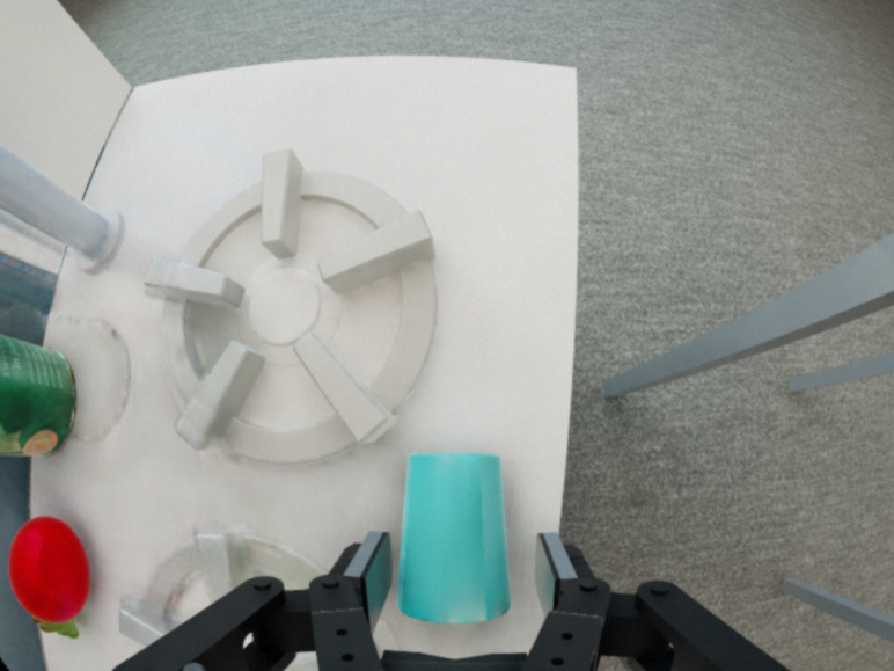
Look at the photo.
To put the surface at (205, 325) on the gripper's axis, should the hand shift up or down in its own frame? Up.
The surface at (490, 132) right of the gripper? Yes.
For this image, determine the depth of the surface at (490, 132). 8.1 in.
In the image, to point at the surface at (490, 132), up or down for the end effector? Up.
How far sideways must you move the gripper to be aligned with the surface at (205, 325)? Left: 4.7 in.
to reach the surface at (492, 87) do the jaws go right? Yes.
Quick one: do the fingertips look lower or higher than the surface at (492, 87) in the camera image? Lower.
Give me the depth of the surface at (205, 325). 7.3 in.
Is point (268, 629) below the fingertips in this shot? Yes.
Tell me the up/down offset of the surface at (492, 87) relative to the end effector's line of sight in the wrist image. Up: 8.1 in.
